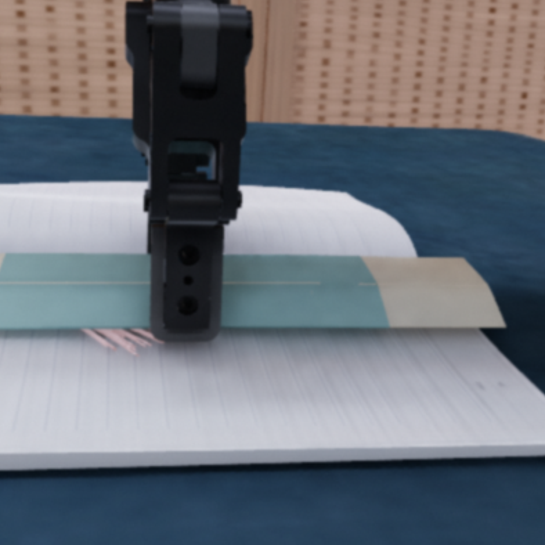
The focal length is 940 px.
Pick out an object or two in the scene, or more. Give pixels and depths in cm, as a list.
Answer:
- green cream strip (32, 288): 30.9 cm

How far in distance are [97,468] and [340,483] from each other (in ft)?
0.203

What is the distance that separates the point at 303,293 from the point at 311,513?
0.106 metres

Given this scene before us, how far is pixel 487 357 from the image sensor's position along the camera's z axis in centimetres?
31.2

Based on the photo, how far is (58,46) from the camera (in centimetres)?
107.2

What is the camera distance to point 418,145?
2.354 feet

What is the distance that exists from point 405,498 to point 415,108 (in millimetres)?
1039

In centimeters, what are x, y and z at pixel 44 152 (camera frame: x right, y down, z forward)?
(-14.9, -7.8, 61.1)

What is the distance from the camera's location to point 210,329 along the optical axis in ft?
0.974

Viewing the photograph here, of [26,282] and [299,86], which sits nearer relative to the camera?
[26,282]

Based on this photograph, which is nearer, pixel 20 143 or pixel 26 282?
pixel 26 282

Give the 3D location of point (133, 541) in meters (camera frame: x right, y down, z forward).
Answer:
(-0.031, 0.060, 0.211)

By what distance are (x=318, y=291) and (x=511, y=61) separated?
1.021m

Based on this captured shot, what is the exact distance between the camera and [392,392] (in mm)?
282

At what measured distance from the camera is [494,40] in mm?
1234

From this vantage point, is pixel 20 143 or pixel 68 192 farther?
pixel 20 143

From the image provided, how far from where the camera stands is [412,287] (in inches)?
12.96

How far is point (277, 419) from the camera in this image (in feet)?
0.853
